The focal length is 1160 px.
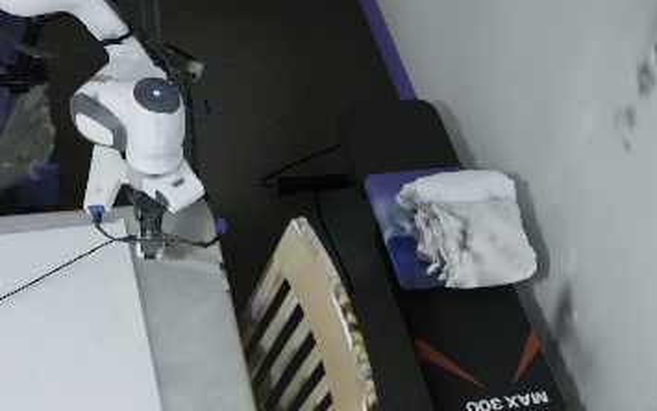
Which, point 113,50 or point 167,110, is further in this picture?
point 113,50

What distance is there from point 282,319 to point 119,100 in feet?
1.83

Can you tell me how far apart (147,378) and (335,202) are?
1446 mm

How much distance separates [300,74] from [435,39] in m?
0.53

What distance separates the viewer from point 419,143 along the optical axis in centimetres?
290.5

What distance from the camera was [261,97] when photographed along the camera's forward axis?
11.685 ft

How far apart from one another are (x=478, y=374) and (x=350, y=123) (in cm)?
78.0

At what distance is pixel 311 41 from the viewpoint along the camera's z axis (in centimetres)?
377.3

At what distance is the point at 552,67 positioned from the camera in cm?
262.7

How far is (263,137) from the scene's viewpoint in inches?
135.55

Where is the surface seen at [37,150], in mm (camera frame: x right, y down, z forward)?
(-569, -107, 2283)

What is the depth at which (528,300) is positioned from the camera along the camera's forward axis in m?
2.86

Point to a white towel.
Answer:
[485, 211]

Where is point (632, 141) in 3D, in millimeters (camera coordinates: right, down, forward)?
(608, -128, 2319)

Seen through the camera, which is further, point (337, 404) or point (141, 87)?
point (337, 404)

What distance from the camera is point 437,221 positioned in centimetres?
254.0

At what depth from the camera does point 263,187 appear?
10.849 ft

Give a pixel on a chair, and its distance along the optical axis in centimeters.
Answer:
[322,315], 196.1 centimeters

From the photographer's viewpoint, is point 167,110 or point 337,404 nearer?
point 167,110
